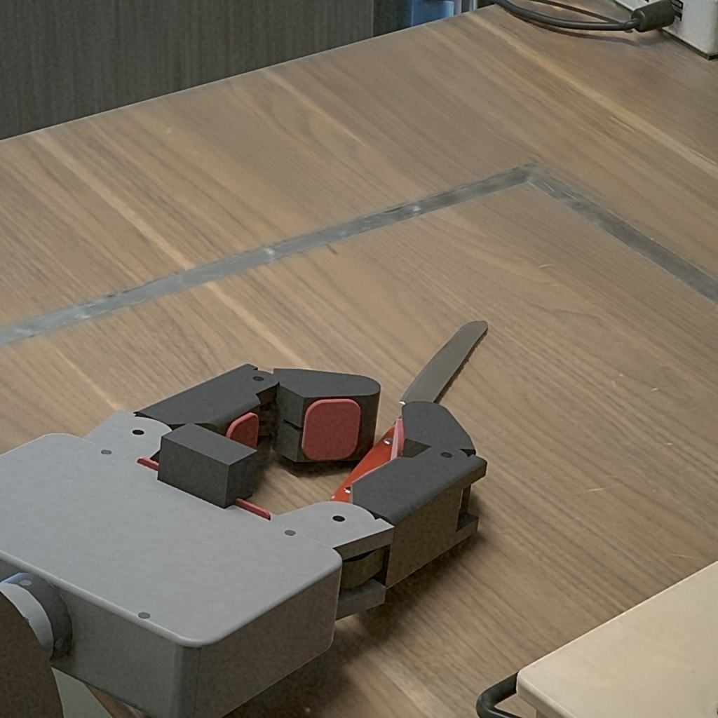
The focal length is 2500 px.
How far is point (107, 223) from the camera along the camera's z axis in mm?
1534

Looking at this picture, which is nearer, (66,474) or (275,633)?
(275,633)

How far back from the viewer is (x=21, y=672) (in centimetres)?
49.0

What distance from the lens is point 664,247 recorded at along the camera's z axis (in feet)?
4.969

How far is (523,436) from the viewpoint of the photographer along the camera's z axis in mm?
1344

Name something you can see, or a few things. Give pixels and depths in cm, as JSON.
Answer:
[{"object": "knife", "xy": [439, 364], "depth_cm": 139.6}]

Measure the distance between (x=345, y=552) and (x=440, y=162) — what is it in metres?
0.506

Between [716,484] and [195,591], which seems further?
[716,484]

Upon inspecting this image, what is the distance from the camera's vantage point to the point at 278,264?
1494 mm

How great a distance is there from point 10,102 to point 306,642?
2.050 metres

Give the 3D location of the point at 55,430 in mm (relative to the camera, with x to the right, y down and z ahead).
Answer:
(-163, 38, 1346)

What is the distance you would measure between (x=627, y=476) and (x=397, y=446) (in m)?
0.132

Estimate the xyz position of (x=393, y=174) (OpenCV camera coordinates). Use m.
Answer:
(0.022, -0.117, 1.589)

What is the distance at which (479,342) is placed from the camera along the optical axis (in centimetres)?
142.3

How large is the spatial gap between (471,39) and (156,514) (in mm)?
697

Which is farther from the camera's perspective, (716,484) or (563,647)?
(716,484)

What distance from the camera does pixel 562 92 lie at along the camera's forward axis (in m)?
1.687

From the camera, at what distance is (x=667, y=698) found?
0.995 m
